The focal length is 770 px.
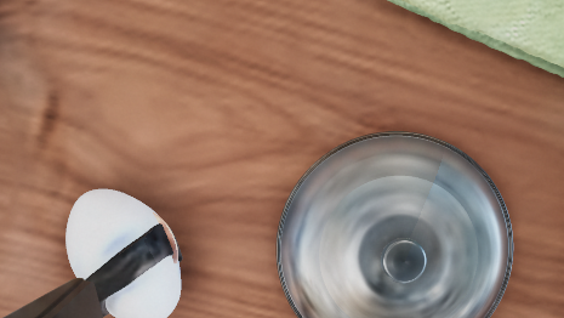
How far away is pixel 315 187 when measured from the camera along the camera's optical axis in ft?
0.964

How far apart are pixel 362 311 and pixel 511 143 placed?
0.285ft

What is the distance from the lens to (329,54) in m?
0.297

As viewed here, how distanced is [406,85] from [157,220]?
108 millimetres

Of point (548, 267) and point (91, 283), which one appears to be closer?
point (91, 283)

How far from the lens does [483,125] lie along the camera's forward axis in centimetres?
30.1

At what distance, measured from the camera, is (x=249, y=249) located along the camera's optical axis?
11.92 inches

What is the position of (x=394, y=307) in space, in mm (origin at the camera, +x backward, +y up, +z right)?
(-292, -56, 43)

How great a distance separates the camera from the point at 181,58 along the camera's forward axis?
0.296 metres

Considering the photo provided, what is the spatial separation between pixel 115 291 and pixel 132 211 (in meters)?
0.029

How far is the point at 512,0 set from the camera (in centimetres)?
28.8

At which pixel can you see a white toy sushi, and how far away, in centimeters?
(110,219), 27.1 centimeters

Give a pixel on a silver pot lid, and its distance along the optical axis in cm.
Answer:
(436,232), 28.9 cm

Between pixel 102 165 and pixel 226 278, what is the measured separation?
6.5 centimetres

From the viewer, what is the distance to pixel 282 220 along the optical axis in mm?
299

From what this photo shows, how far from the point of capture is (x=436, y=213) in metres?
0.290

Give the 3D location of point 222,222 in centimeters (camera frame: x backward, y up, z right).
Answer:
(-30.2, -2.5, -2.3)

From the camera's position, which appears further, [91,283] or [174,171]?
[174,171]
